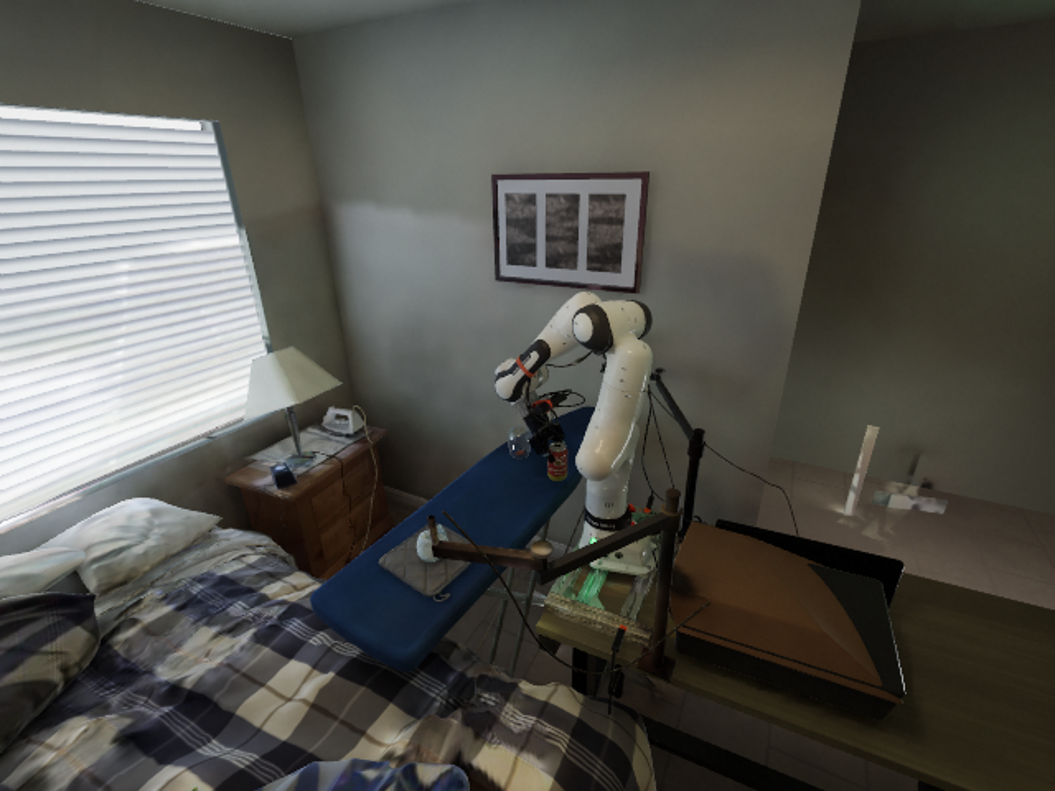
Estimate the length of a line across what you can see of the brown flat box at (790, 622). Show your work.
Actual size ≈ 36.0 cm
Opposite edges: (776, 685), (810, 539)
Size in the image = √((810 - 776)² + (685 - 539)²) = 150 px
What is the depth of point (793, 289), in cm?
168.3
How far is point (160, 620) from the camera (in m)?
1.40
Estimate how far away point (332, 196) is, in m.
2.49
